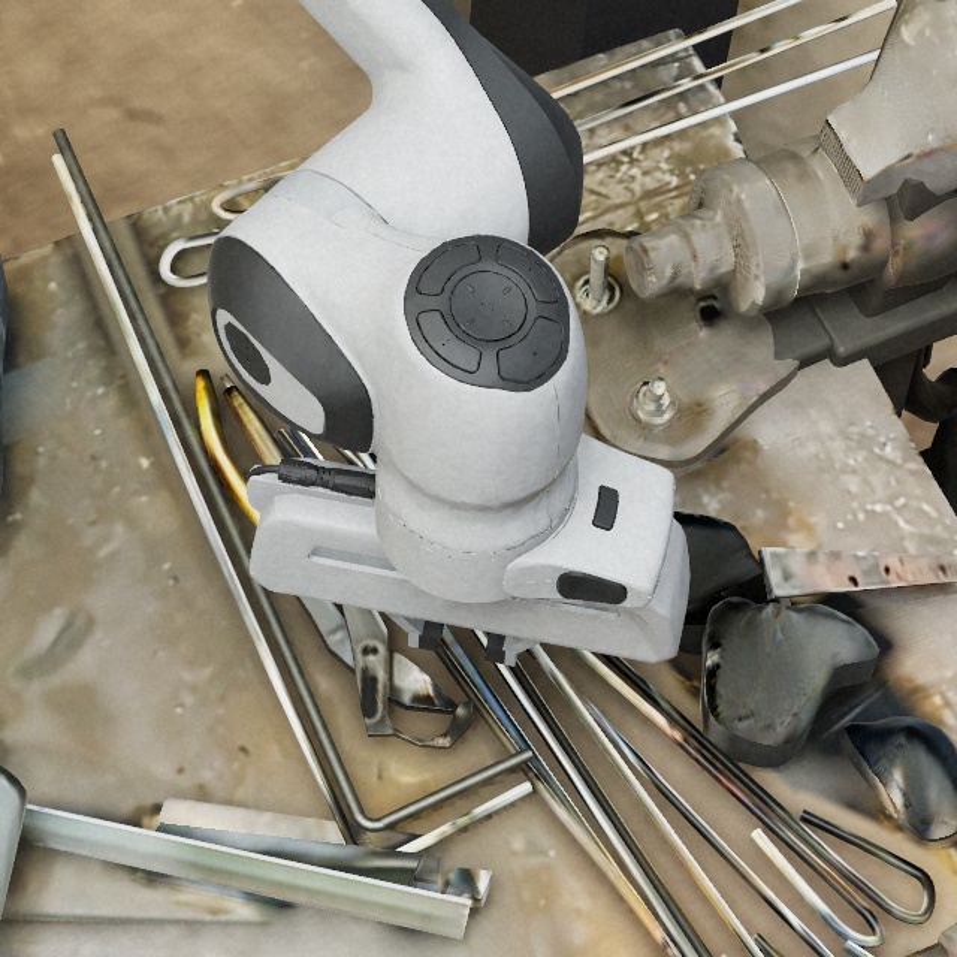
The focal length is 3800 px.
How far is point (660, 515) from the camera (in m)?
1.677
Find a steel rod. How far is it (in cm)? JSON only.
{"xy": [621, 830], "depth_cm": 188.3}
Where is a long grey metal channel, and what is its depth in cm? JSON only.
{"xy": [108, 839], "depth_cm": 185.9}
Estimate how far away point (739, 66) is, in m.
2.119
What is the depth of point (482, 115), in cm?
163.1
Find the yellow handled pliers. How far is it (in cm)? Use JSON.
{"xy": [346, 634], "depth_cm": 192.8}
